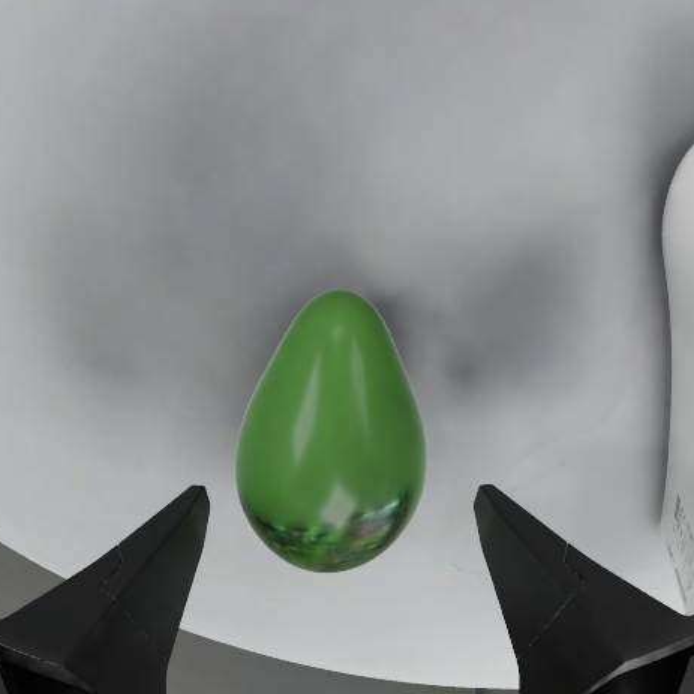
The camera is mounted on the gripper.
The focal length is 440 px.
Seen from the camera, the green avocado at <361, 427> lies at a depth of 104 mm.
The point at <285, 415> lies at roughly 106 mm from the camera.
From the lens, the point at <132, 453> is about 174 mm away.
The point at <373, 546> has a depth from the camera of 114 mm.
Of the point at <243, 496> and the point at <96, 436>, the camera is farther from the point at <96, 436>.
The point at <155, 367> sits 151 mm from the camera.
